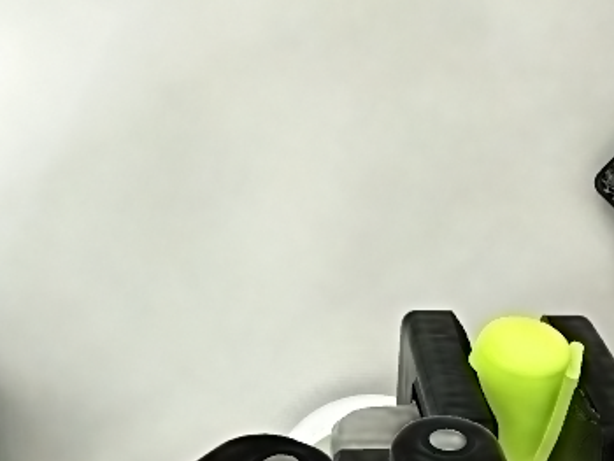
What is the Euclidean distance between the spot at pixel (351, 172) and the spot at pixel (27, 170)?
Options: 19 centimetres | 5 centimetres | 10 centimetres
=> 10 centimetres
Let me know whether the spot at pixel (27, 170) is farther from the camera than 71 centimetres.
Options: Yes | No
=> No
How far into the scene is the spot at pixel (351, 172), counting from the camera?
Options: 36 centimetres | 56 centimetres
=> 36 centimetres
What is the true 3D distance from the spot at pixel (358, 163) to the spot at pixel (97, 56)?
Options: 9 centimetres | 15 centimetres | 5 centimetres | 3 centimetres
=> 9 centimetres
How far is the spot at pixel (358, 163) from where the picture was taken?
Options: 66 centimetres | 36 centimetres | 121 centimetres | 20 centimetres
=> 36 centimetres
